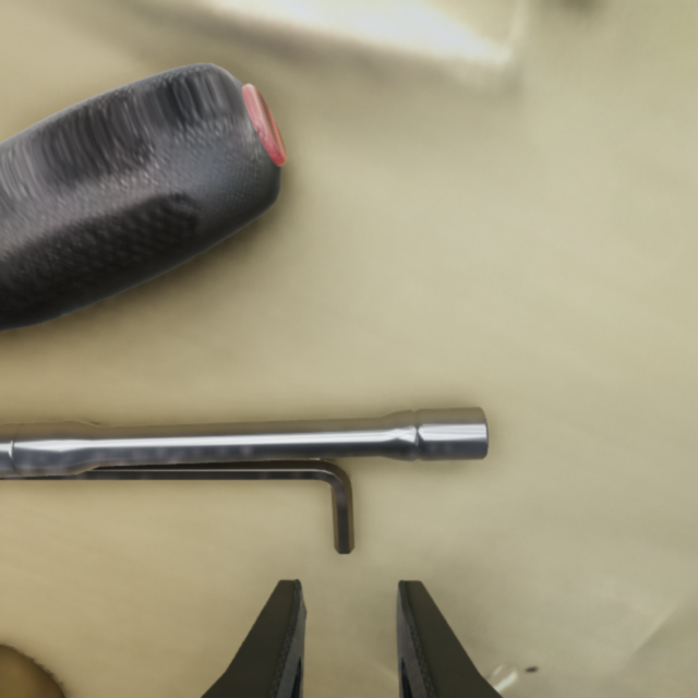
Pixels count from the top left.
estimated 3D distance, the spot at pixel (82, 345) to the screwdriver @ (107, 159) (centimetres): 5.8
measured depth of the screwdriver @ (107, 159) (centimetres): 8.8
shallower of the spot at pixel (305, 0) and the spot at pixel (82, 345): spot at pixel (305, 0)
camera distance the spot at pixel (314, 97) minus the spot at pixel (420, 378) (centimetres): -2.4
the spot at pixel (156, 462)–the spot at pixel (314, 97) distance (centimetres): 8.6
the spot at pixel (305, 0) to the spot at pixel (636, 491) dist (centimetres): 13.6
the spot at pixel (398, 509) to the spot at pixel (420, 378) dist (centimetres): 3.8
